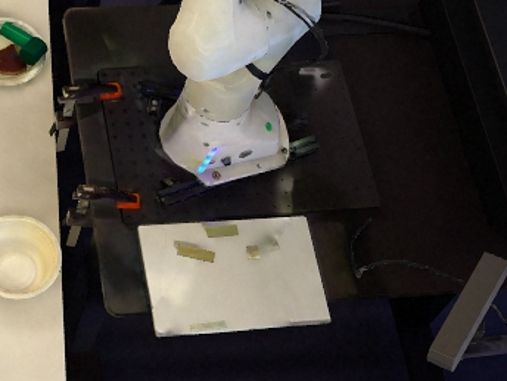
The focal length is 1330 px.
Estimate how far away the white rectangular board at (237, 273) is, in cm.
225.3
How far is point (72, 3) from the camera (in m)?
3.023
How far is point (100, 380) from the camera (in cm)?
292.0
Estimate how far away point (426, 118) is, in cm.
241.2
